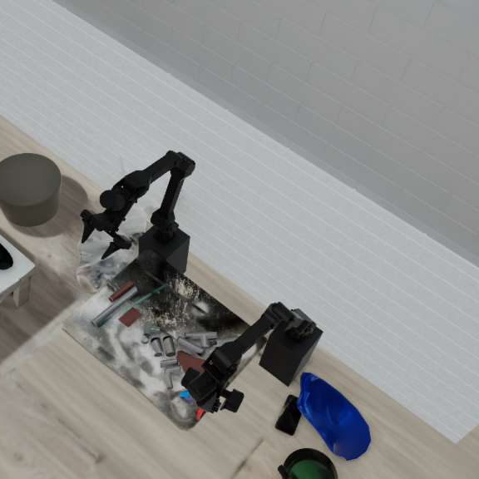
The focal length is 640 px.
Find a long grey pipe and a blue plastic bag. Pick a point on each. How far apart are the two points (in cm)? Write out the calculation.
Long grey pipe: at (130, 291), depth ≈ 227.6 cm
Blue plastic bag: at (345, 418), depth ≈ 231.5 cm
Gap in the image plane ≈ 89.6 cm
Depth gap = 231.5 - 227.6 = 3.9 cm
Distance = sqrt(gap in the image plane^2 + depth gap^2) = sqrt(89.6^2 + 3.9^2) = 89.7 cm
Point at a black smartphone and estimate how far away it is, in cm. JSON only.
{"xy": [286, 424], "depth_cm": 233.0}
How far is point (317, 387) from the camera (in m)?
2.372
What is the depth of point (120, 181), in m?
2.005
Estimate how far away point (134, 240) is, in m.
2.624
